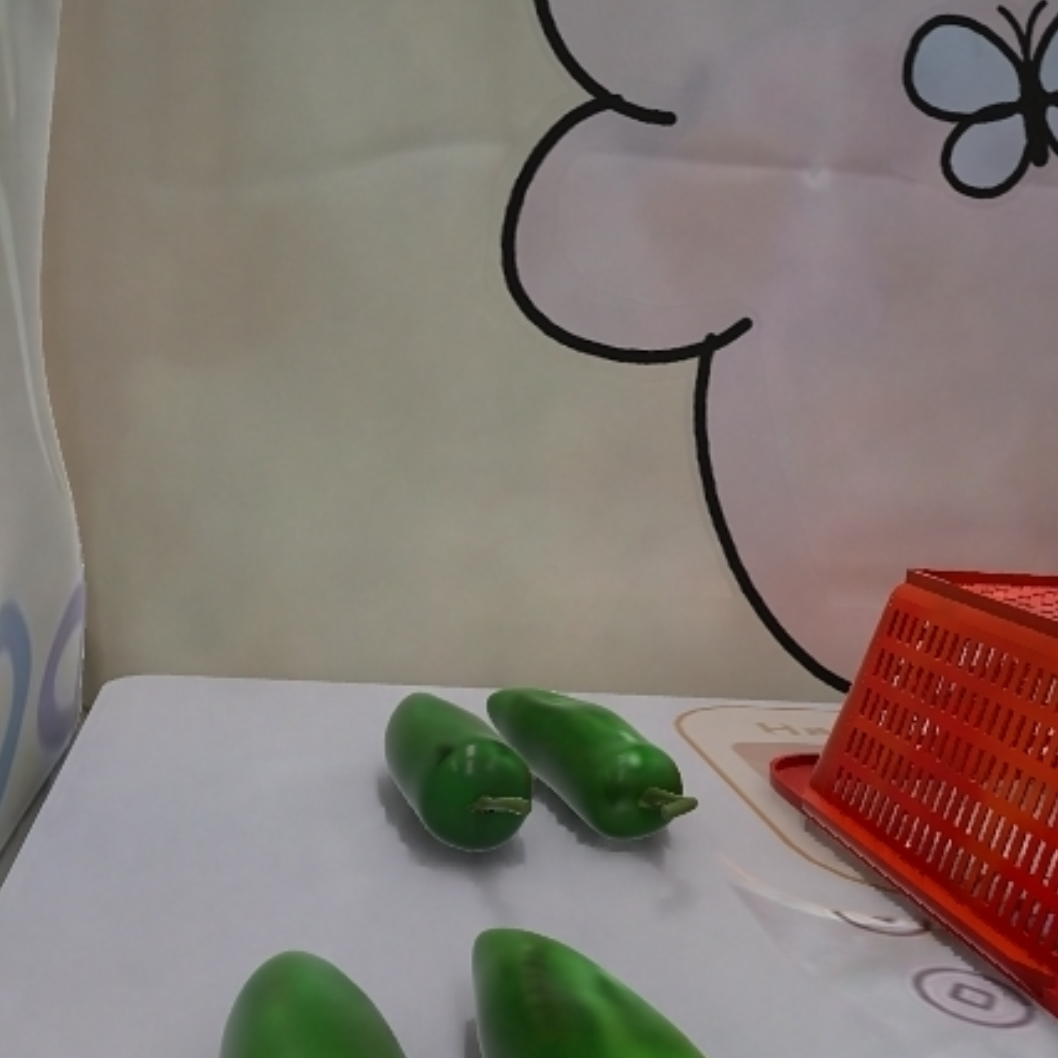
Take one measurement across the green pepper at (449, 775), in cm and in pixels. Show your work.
True span ≈ 4.1 cm
Endpoints: (415, 810), (494, 731)
Span in the image = sqrt((494 - 415)^2 + (810 - 731)^2) = 112 px
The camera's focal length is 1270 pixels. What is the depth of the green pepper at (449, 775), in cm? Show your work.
Distance from the camera = focal length * true span / span in the image = 1270 * 4.1 / 112 = 46.5 cm
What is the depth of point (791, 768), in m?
0.567
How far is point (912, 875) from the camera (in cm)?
43.3
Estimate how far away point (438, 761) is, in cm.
43.6
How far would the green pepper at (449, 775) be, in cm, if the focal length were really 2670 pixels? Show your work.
Distance from the camera = focal length * true span / span in the image = 2670 * 4.1 / 112 = 97.7 cm
